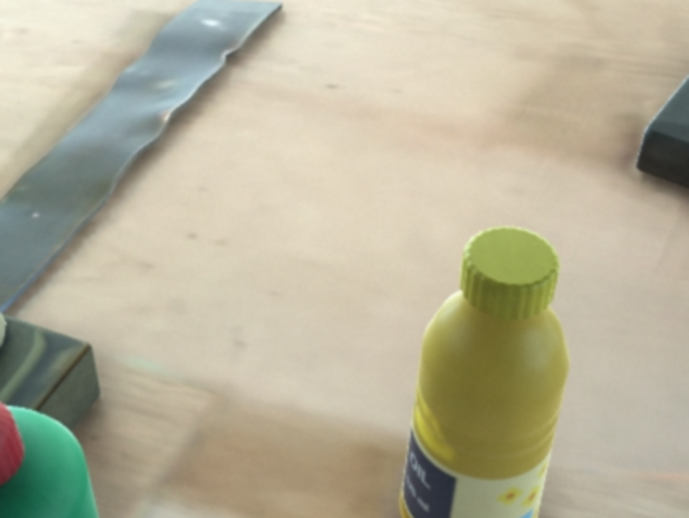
<question>Can you see whether the yellow bottle at (x=475, y=454) or pixel (x=566, y=109) is farther from the camera?</question>
<answer>pixel (x=566, y=109)</answer>
<question>Give me the depth of pixel (x=435, y=459).</question>
<answer>about 32.3 centimetres</answer>
<question>Find the real distance, not the image one, between the long flat grey strip at (x=35, y=233) and pixel (x=435, y=459).</question>
<answer>about 22.8 centimetres</answer>
<question>what is distance of pixel (x=412, y=347) to the camera</question>
<answer>about 42.6 centimetres</answer>
<question>The long flat grey strip at (x=35, y=233) — depth?</question>
<answer>about 46.3 centimetres</answer>
